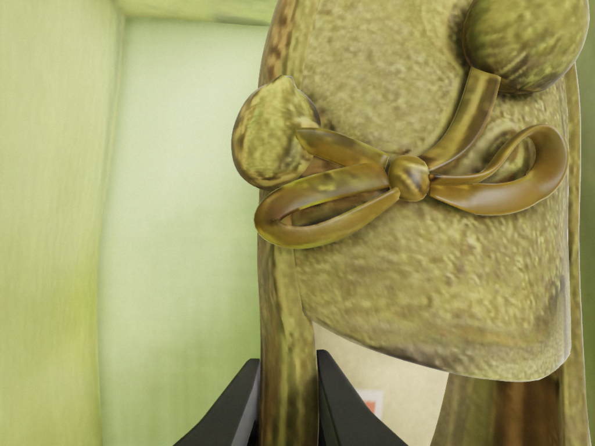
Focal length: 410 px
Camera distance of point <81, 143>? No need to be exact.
18cm.
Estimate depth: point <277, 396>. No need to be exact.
9cm.
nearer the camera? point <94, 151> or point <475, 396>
Point <475, 396>.
